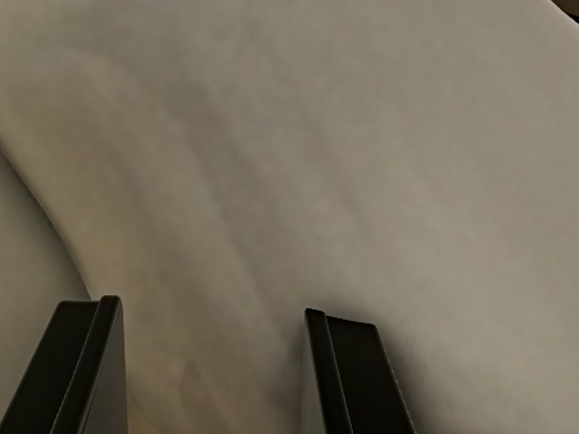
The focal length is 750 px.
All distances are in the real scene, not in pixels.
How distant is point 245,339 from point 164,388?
0.099 feet

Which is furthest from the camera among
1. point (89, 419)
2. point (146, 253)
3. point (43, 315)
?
point (43, 315)

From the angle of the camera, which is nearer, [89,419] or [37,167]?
[89,419]

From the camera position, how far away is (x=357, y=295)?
0.08 m

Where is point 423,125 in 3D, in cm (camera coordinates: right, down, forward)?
(1.4, -1.0, 8.0)

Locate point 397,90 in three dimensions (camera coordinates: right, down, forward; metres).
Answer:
(0.011, -0.013, 0.079)

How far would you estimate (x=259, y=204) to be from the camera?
0.255 feet

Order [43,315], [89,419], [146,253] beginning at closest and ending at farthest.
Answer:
[89,419] → [146,253] → [43,315]

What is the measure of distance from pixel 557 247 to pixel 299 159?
3.0 centimetres

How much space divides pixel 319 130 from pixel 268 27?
1.2 centimetres

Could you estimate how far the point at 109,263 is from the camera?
0.10 m

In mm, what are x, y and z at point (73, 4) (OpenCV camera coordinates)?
(-24, -24, 82)

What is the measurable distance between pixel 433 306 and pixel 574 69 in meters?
0.05

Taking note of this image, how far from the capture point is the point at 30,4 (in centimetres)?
8.9

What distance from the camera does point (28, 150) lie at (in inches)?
4.09

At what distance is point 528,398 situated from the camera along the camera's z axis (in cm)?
7.4

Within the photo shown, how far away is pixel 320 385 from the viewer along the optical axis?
6.4cm

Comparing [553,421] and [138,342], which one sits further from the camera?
[138,342]

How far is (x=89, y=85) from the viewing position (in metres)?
0.08

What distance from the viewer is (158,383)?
0.11 m

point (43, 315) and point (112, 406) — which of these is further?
point (43, 315)
